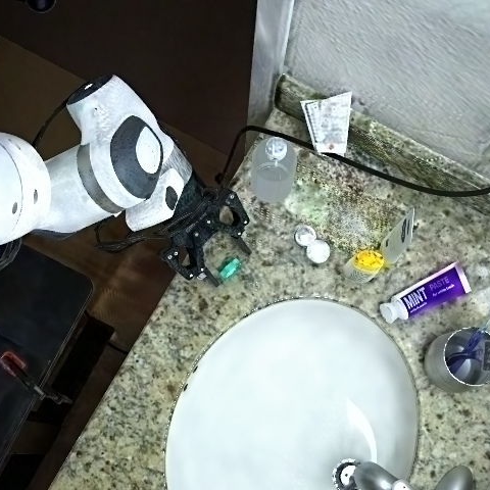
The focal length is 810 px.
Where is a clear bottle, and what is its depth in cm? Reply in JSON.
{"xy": [267, 183], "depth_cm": 115.7}
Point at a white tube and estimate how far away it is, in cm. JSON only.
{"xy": [400, 243], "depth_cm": 111.3}
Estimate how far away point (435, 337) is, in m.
1.198
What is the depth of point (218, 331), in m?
1.202
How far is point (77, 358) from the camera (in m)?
2.022
